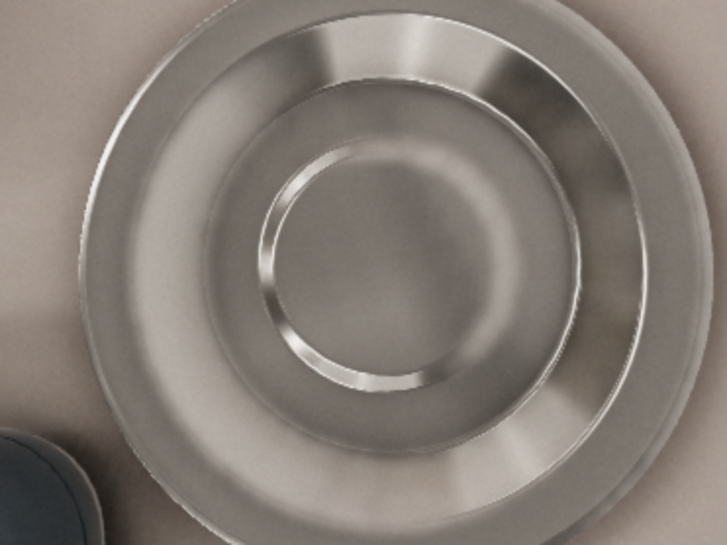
pixel x=175, y=153 distance to camera (centimetres): 16.2
depth to the silver metal dish located at x=481, y=218 (centimetres): 16.6
Euclidean distance pixel x=40, y=261 to the silver metal dish located at x=481, y=218 (centimetres): 10.9
pixel x=400, y=506 range from camera (centimetres): 15.8
range to pixel x=91, y=208 (centimetres): 15.9
pixel x=439, y=365 z distance from camera (centimetres): 16.6
depth of pixel x=44, y=314 (centimetres): 17.5
pixel x=551, y=222 depth estimate (centimetres): 16.6
